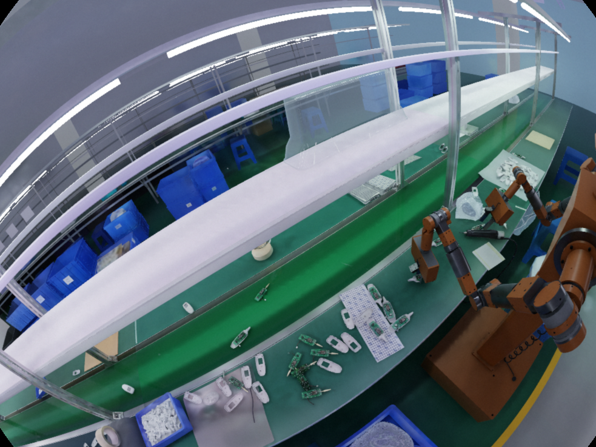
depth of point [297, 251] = 49.3 inches
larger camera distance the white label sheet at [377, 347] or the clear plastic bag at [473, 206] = the clear plastic bag
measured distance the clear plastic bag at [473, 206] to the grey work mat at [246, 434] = 55.7 inches
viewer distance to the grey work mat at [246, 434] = 25.0 inches
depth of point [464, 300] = 58.1 inches
